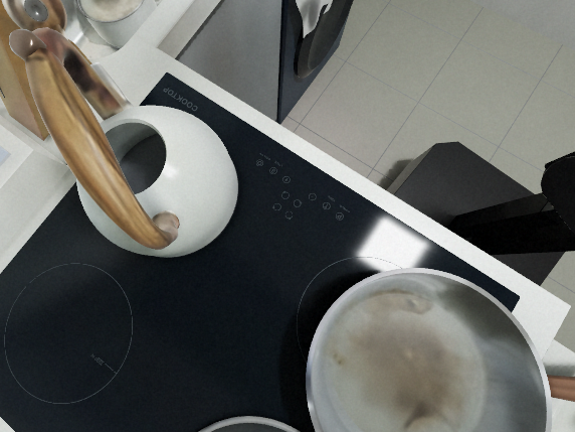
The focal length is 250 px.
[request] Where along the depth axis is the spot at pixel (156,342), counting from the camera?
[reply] approx. 311mm
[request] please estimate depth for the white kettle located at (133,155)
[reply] approx. 350mm
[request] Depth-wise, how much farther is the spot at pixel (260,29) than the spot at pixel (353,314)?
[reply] approx. 369mm
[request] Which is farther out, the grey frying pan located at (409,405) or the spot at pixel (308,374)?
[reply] the grey frying pan located at (409,405)
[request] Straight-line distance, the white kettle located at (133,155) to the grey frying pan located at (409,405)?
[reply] approx. 494mm
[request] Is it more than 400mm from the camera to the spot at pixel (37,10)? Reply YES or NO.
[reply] NO
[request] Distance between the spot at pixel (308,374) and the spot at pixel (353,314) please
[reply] approx. 97mm
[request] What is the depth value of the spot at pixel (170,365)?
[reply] approx. 308mm
